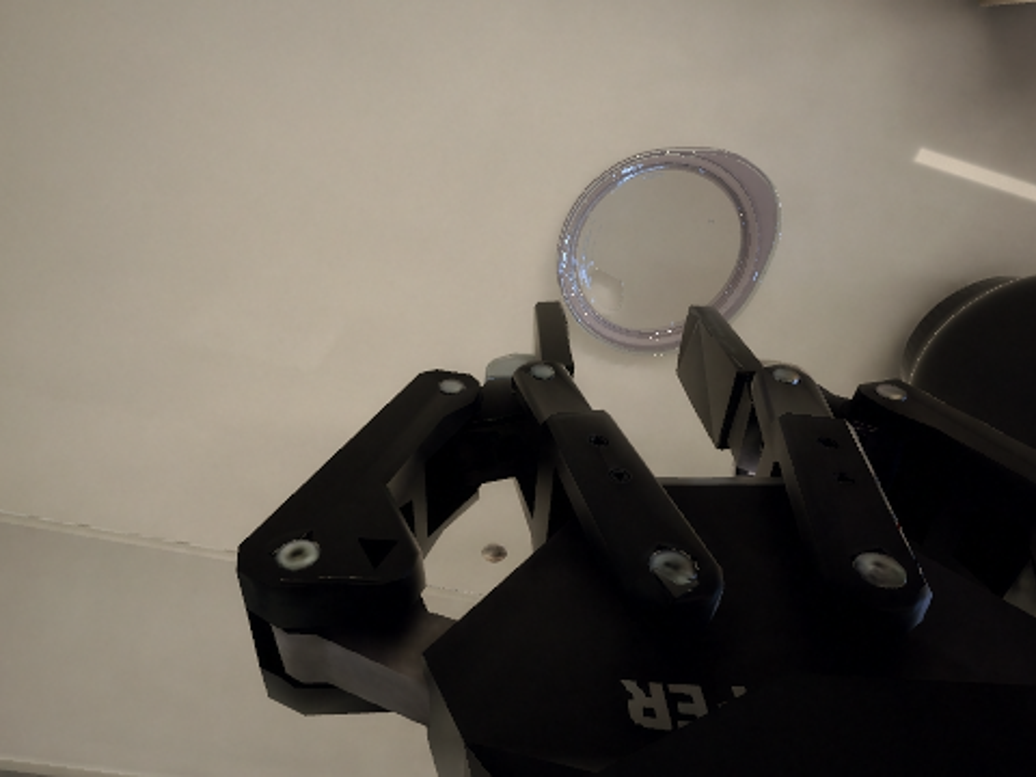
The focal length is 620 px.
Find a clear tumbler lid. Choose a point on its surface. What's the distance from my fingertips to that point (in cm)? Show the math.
Where the fingertips would meet: at (619, 342), depth ≈ 17.2 cm
Clear tumbler lid: at (657, 206), depth ≈ 22.9 cm
Forward = object depth − fingertip depth = 22.9 − 17.2 = 5.7 cm
Right of the fingertips ≈ 2.4 cm
Down from the fingertips ≈ -5.4 cm
Distance = √(forward² + right² + down²) = √(5.7² + 2.4² + (-5.4)²) = 8.2 cm
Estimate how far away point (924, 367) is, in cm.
23.6
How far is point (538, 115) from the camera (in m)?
0.221
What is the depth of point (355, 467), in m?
0.097
